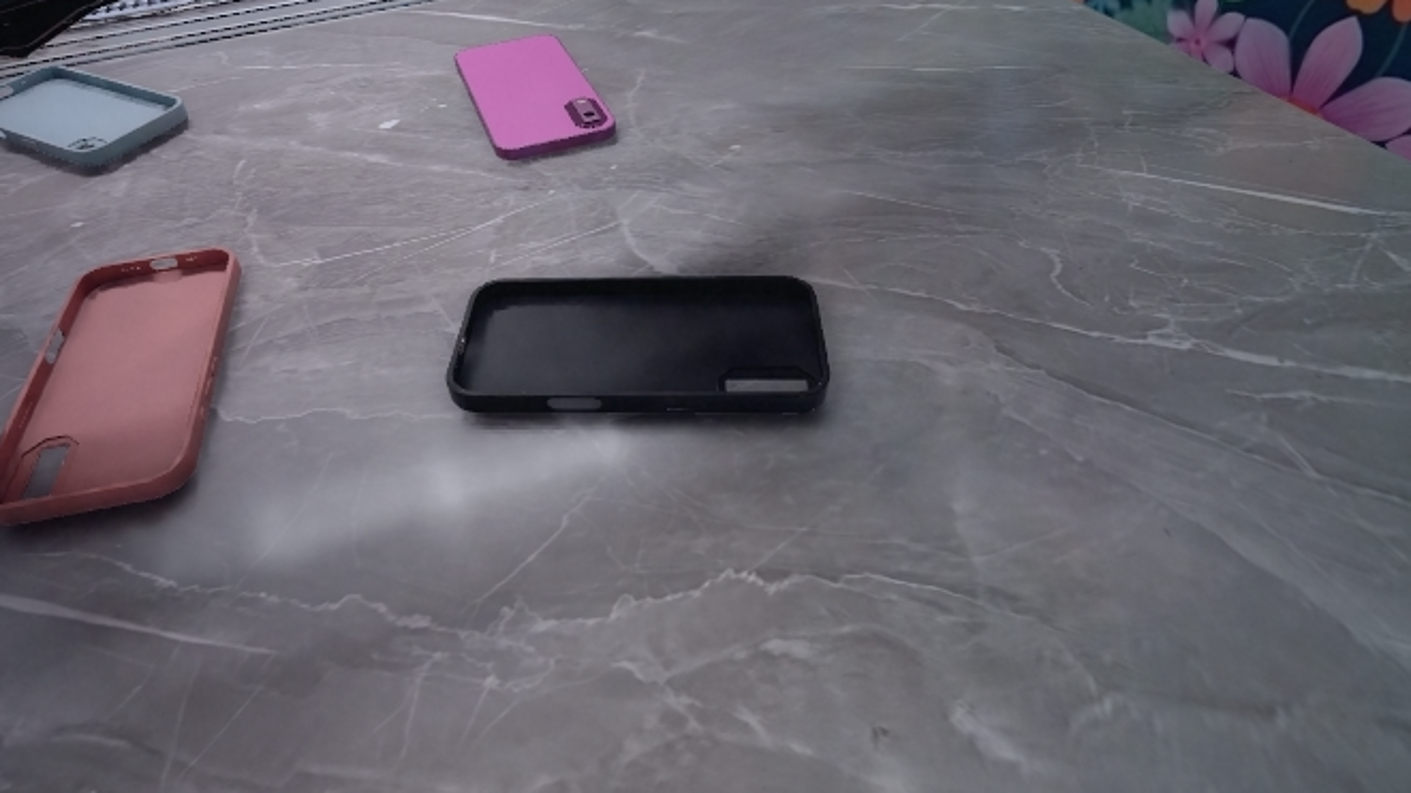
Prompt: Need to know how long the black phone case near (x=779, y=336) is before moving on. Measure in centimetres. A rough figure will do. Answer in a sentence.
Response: The physical length of the black phone case near (x=779, y=336) comes to roughly 16 centimetres.

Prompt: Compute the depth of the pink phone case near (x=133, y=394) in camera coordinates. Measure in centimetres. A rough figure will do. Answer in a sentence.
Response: From the viewpoint of this photo, the pink phone case near (x=133, y=394) is 34 centimetres away.

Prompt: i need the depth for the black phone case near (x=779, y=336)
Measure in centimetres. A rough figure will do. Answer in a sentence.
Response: From the lens, the black phone case near (x=779, y=336) is about 34 centimetres away.

